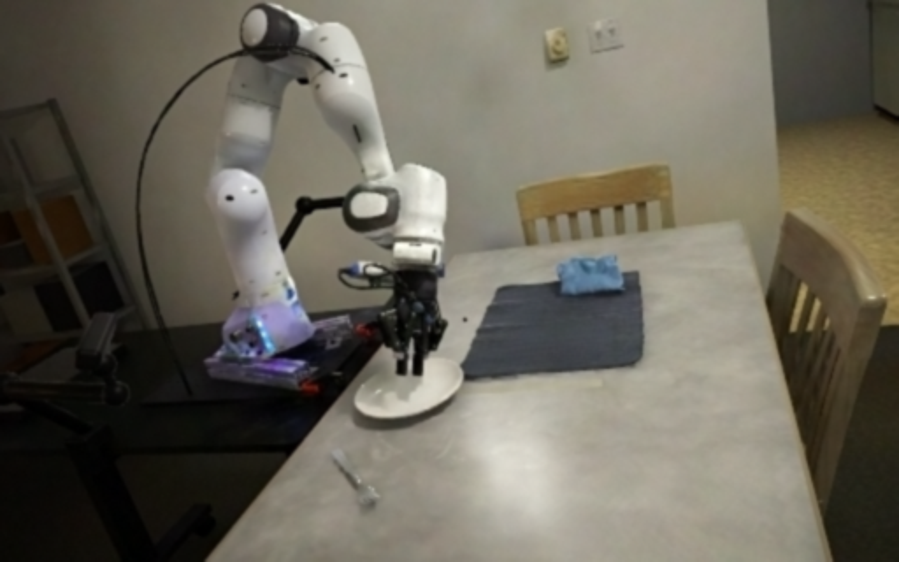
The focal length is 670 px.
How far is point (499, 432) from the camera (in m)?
1.034
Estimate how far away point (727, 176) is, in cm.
242.9
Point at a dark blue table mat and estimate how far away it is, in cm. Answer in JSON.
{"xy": [541, 320], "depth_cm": 137.3}
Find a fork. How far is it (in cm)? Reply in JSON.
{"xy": [338, 453], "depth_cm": 107.3}
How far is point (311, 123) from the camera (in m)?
2.824
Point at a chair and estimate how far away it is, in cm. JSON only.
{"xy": [601, 187], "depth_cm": 186.4}
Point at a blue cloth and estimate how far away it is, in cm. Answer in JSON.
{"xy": [596, 278], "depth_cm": 142.8}
